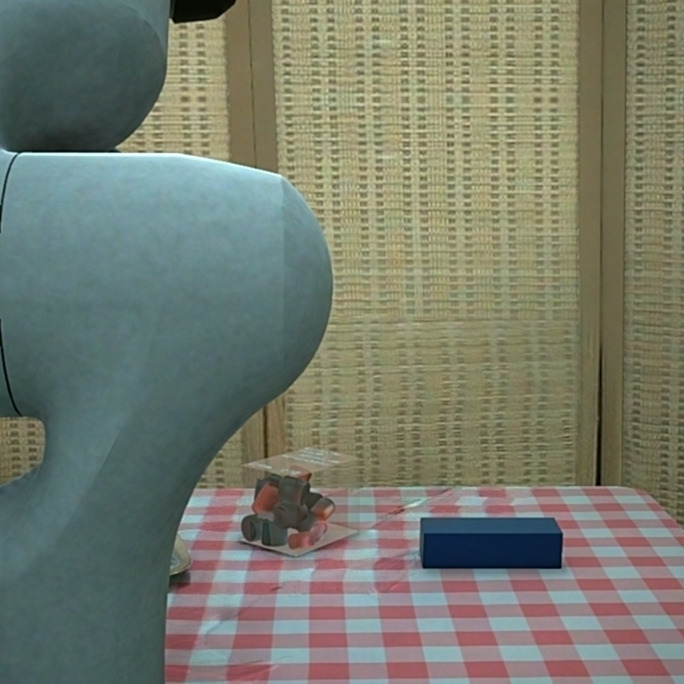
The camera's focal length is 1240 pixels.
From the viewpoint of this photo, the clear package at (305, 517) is 1.20 m away.
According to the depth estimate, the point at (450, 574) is 1.15 m from the camera.
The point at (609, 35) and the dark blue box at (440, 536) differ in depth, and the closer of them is the dark blue box at (440, 536).
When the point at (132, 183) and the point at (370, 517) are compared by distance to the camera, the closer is the point at (132, 183).
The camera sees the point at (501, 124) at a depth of 1.68 m.
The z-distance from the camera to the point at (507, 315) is 1.72 m.
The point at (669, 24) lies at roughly 1.62 m from the camera.
